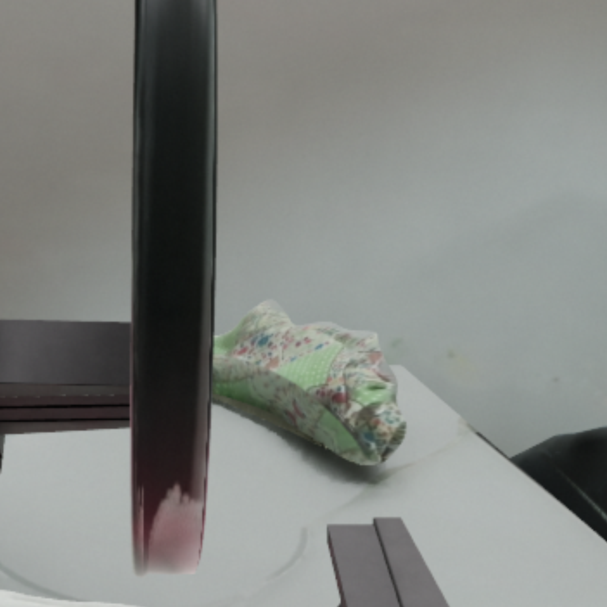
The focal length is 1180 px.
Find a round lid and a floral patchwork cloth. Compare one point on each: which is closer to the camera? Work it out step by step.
Round lid: pixel (165, 92), depth ≈ 20.9 cm
Floral patchwork cloth: pixel (306, 393), depth ≈ 82.4 cm
Depths: 20.9 < 82.4
Closer: round lid
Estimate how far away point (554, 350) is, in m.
1.608
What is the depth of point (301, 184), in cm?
143.7
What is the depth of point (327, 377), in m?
0.811
